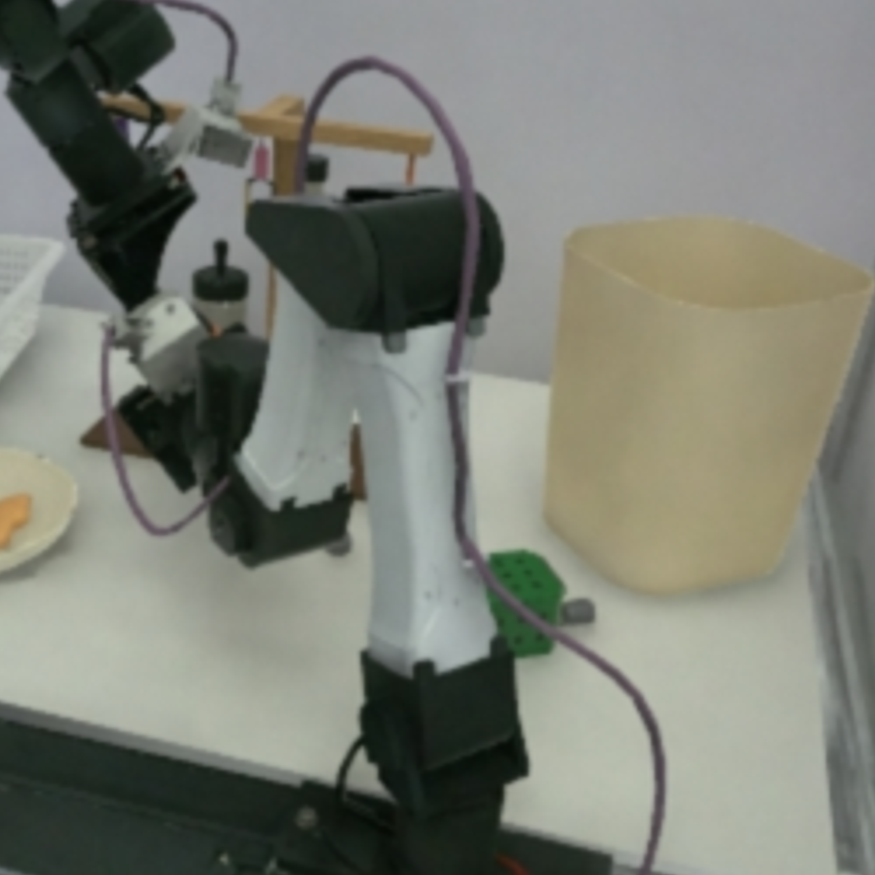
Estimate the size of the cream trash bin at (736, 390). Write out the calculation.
Real size ≈ 34.0 cm
Edge pixels: (689, 591), (723, 217)
Size in the image = √((723 − 689)² + (591 − 217)²) = 376 px
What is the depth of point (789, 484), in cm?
104.1
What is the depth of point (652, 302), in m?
0.943
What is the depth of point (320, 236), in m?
0.658
